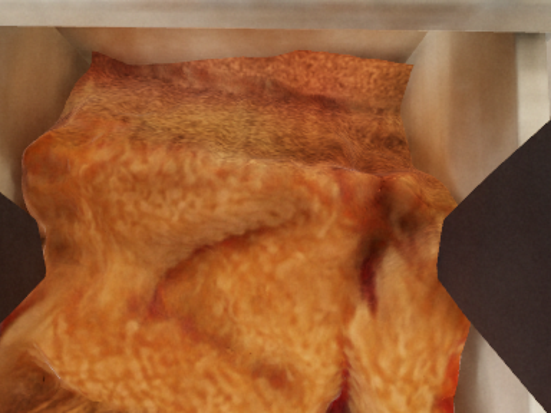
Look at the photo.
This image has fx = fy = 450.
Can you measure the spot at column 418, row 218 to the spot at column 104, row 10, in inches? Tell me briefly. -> approx 2.9 inches
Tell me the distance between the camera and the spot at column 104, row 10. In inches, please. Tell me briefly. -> Looks like 2.7 inches.
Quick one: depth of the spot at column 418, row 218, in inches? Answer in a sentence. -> Its depth is about 4.0 inches.
